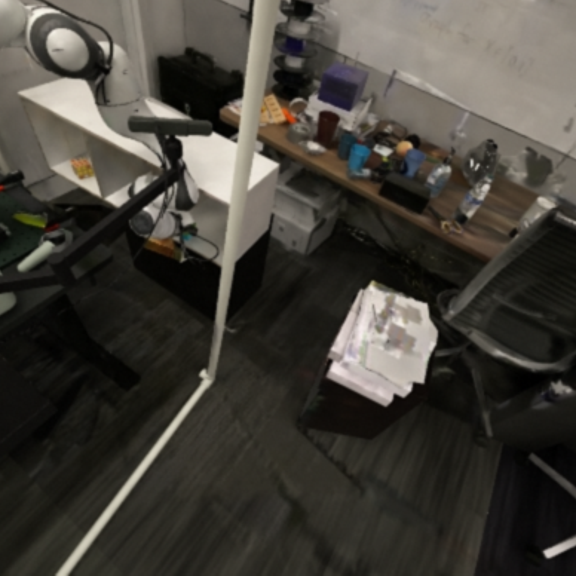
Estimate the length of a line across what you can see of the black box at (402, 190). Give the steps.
Physical size ≈ 18.3 cm
Opposite edges: (383, 181), (427, 203)
Size in pixels = sqrt((427 - 383)^2 + (203 - 181)^2) = 49 px
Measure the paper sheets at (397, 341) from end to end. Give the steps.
Physical size ≈ 23.4 cm
Opposite edges: (356, 330), (431, 350)
Size in pixels = sqrt((431 - 356)^2 + (350 - 330)^2) = 78 px
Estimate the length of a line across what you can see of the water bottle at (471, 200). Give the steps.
Physical size ≈ 19.4 cm
Opposite edges: (457, 220), (491, 175)
Size in pixels = sqrt((491 - 457)^2 + (220 - 175)^2) = 56 px
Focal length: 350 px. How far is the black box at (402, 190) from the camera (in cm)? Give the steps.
Depth = focal length * physical size / size in pixels = 350 * 18.3 / 49 = 130.7 cm
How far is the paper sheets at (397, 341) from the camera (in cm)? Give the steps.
Depth = focal length * physical size / size in pixels = 350 * 23.4 / 78 = 105.0 cm
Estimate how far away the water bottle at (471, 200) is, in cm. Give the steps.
Depth = focal length * physical size / size in pixels = 350 * 19.4 / 56 = 121.2 cm
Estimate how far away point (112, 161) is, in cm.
134.3
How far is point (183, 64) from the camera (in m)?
2.013
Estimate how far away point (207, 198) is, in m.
1.503
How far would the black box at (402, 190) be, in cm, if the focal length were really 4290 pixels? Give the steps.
Depth = focal length * physical size / size in pixels = 4290 * 18.3 / 49 = 1602.2 cm
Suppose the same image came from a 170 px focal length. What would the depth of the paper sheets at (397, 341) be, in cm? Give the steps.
Depth = focal length * physical size / size in pixels = 170 * 23.4 / 78 = 51.0 cm
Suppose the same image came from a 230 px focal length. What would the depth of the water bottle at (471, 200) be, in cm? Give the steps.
Depth = focal length * physical size / size in pixels = 230 * 19.4 / 56 = 79.7 cm
